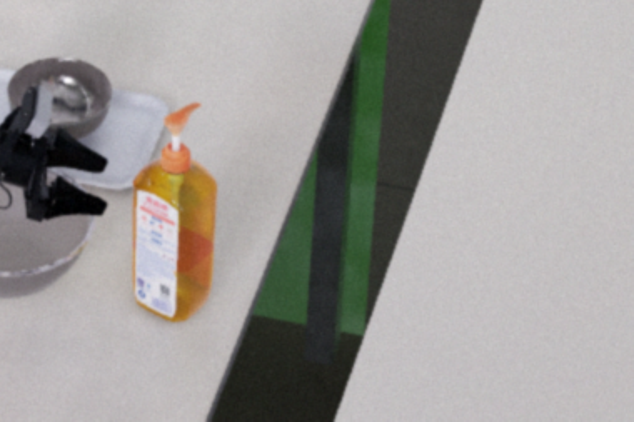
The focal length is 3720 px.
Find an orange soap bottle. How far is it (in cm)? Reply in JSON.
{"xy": [177, 182], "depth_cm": 445.6}
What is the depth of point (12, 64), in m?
4.962
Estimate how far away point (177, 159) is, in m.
4.445
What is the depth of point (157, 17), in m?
5.045
